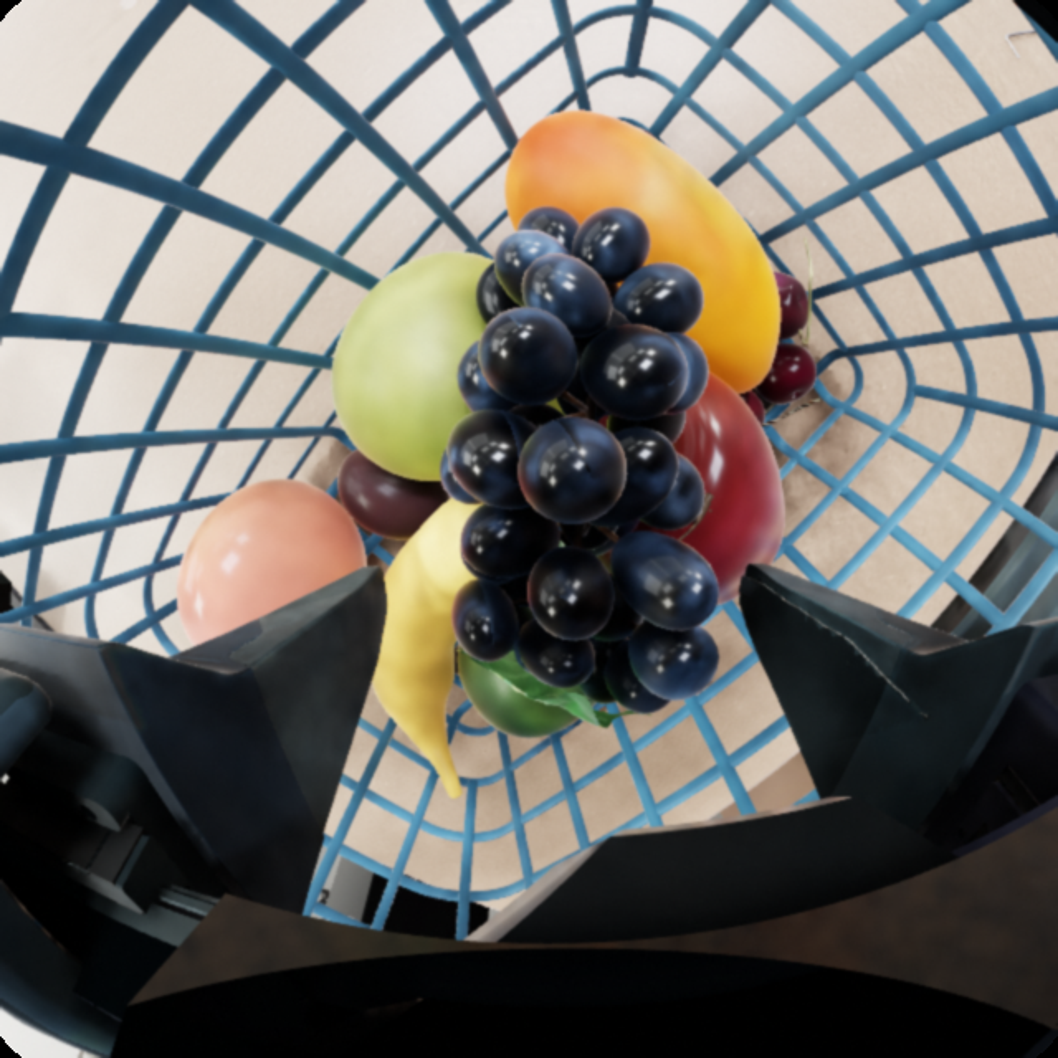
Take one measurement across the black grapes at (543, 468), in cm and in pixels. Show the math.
Actual span ≈ 5.5 cm
Edges: (440, 473), (690, 462)
Span in the image = √((690 - 440)² + (473 - 462)²) = 250 px
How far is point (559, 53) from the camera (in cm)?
13.9
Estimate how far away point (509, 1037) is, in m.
0.01
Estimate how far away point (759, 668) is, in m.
0.24
